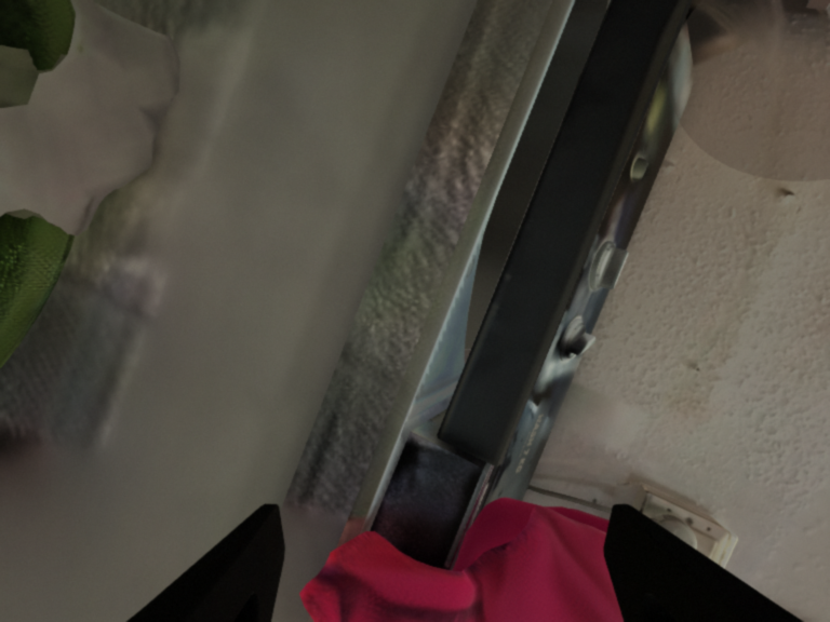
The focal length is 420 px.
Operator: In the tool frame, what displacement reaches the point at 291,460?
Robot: Left 6.4 centimeters, down 6.2 centimeters, forward 9.2 centimeters
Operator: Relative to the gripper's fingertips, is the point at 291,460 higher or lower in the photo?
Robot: Higher
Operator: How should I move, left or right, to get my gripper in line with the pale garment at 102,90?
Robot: Left
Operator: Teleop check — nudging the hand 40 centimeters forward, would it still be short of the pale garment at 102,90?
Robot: Nope
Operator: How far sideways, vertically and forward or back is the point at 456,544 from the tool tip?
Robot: Right 1.1 centimeters, down 7.8 centimeters, forward 6.0 centimeters
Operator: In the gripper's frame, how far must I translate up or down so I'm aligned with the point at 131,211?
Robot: Up 4.1 centimeters
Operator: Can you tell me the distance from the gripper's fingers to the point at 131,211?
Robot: 24.9 centimeters
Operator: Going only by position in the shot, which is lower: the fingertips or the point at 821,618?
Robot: The point at 821,618
